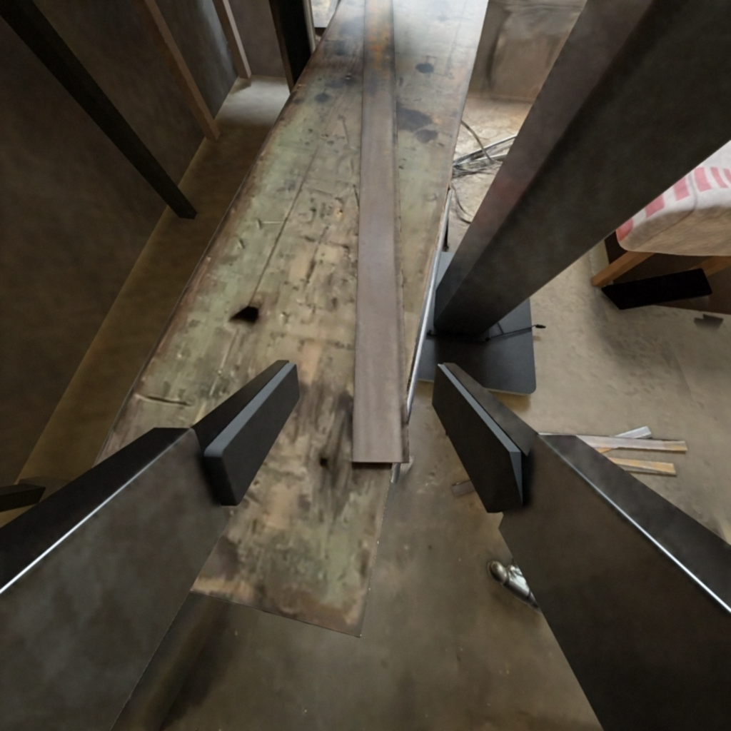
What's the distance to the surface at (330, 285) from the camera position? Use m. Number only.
0.14
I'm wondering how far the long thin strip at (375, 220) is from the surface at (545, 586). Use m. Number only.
0.19
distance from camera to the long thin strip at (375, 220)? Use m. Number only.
0.15
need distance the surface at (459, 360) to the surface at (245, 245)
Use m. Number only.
0.63
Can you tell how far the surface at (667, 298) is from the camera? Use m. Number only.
0.68
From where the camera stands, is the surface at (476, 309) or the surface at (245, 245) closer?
surface at (245, 245)
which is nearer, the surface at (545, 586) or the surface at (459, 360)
surface at (545, 586)
